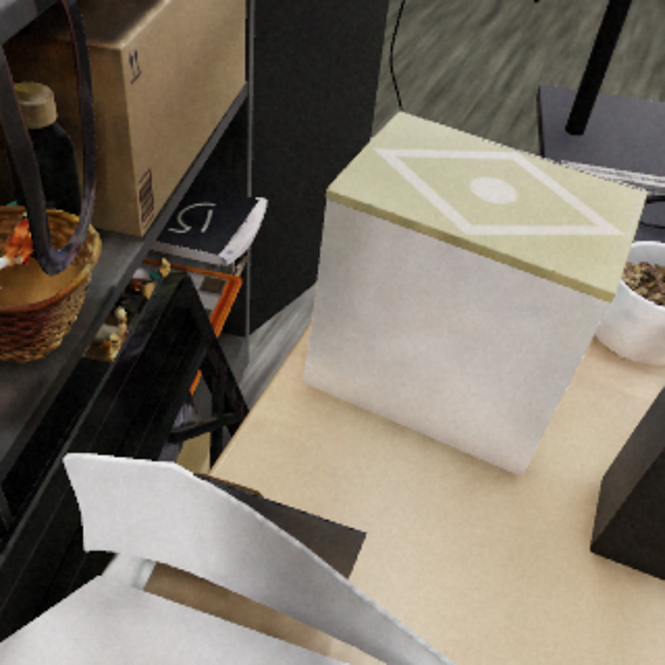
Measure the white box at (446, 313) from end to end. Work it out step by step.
True span ≈ 18.5 cm
Edge pixels: (409, 427), (503, 145)
Apparent span = √((503 − 409)² + (427 − 145)²) = 297 px
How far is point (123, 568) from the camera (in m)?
0.412
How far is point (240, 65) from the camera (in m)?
1.297
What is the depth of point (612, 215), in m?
0.432
